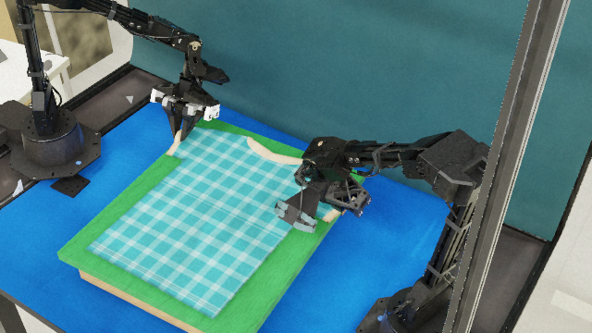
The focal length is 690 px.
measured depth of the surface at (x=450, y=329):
62 centimetres
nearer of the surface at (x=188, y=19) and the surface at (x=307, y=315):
the surface at (x=307, y=315)
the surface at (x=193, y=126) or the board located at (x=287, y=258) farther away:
the surface at (x=193, y=126)
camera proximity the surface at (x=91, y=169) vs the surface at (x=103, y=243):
the surface at (x=103, y=243)
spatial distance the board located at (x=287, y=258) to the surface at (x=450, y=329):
70 centimetres
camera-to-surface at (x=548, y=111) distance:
129 centimetres
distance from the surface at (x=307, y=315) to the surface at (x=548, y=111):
59 centimetres
